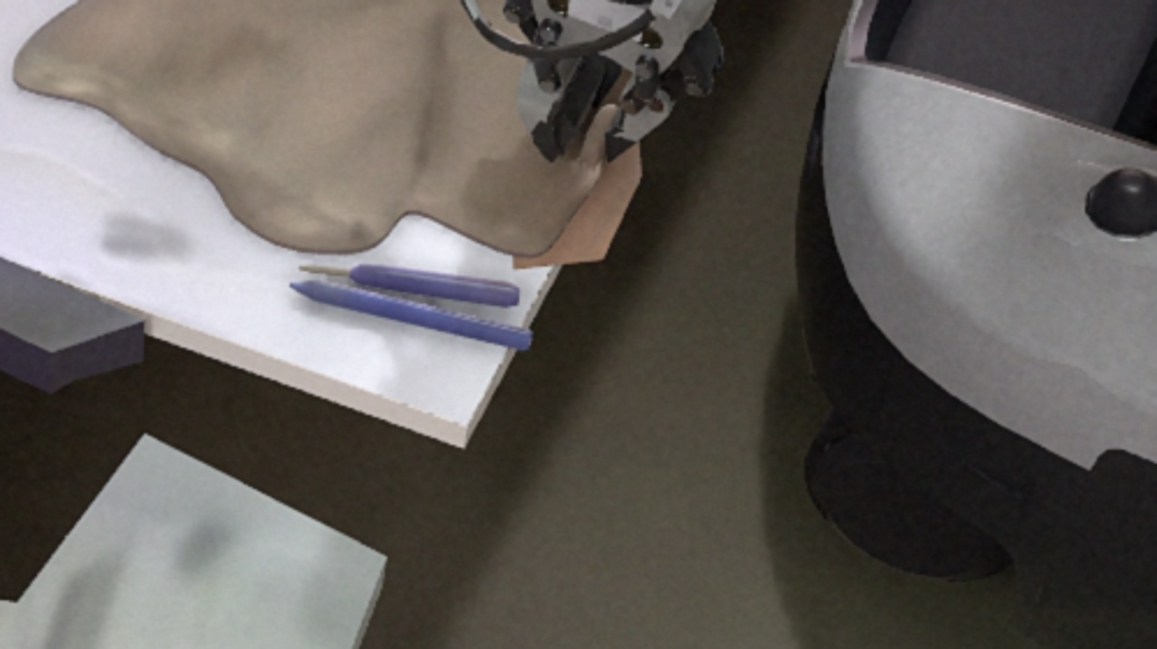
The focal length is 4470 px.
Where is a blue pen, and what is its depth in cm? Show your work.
Location: (404, 314)
Edges: (290, 284), (530, 341)
Size in pixels = sqrt((530 - 290)^2 + (341 - 284)^2) = 247 px
Real size ≈ 10.5 cm
Depth = focal length * real size / size in pixels = 4470 * 10.5 / 247 = 190.0 cm
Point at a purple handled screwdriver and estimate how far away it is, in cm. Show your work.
Location: (432, 286)
Edges: (299, 266), (519, 296)
Size in pixels = sqrt((519 - 299)^2 + (296 - 266)^2) = 222 px
Real size ≈ 9.5 cm
Depth = focal length * real size / size in pixels = 4470 * 9.5 / 222 = 191.3 cm
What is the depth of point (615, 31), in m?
1.807
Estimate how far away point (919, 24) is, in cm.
271.6
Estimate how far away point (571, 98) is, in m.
1.926
